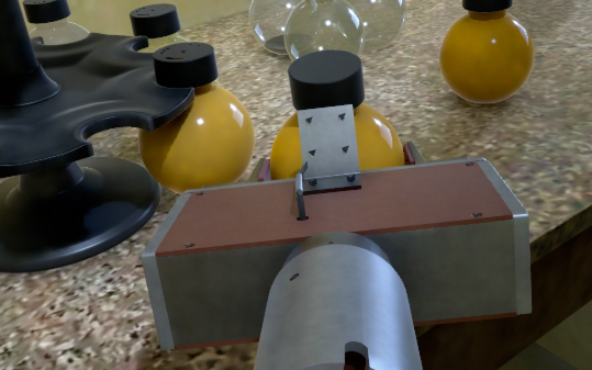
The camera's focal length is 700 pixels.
Along the camera's viewing axis, the orange spice jar located at (490, 59) is 57.4 centimetres out.
From where the picture was taken, pixel (487, 75) is about 58.0 centimetres away.
The camera's distance to pixel (305, 344) comes out to 18.8 centimetres.
In camera coordinates, pixel (245, 103) has a depth of 67.6 centimetres.
Of the two, pixel (86, 272) and pixel (265, 267), the farther is pixel (86, 272).
